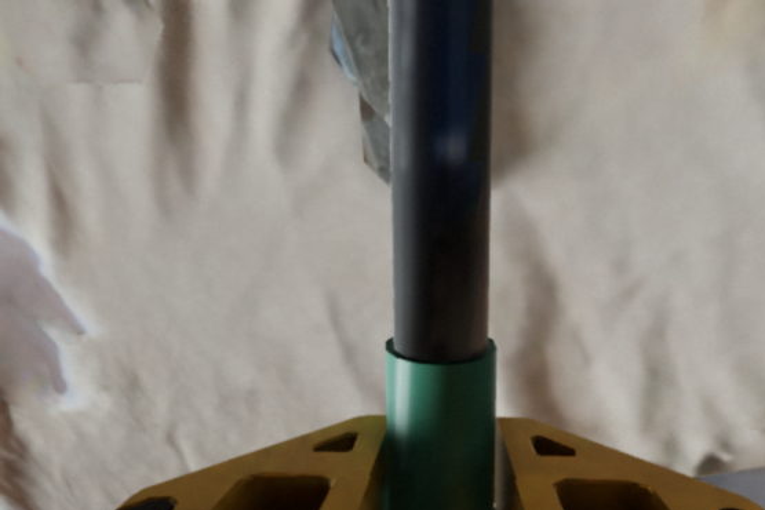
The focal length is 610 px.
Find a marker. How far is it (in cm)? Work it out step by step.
Pixel: (426, 36)
Edge pixels: (391, 181), (490, 181)
Apparent span = 490 - 391 = 99 px
True span ≈ 1.2 cm
Distance = focal length × true span / apparent span = 610 × 1.2 / 99 = 7.4 cm
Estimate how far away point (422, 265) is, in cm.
7.5
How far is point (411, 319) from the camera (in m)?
0.077
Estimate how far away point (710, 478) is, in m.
0.572
